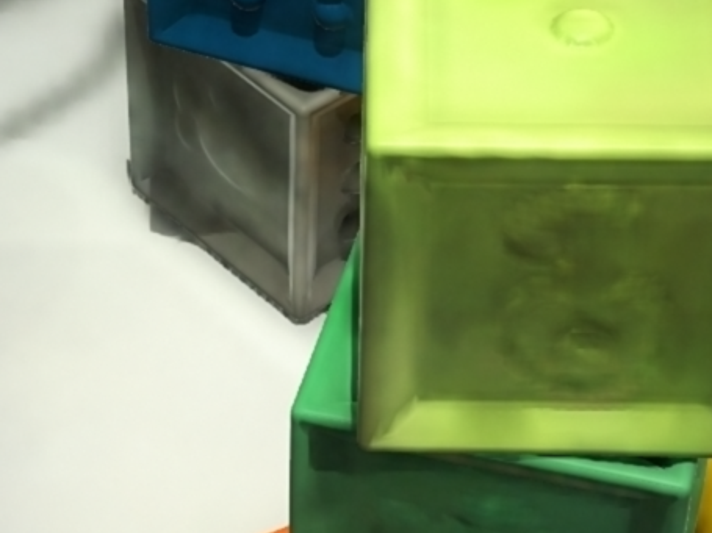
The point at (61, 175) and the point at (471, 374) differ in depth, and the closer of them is the point at (471, 374).
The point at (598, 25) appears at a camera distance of 13.0 in.
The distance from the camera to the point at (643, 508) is 13.9 in.
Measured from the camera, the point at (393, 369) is 13.3 in away.
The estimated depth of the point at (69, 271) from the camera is 20.9 in.
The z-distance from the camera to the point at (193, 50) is 19.4 in.
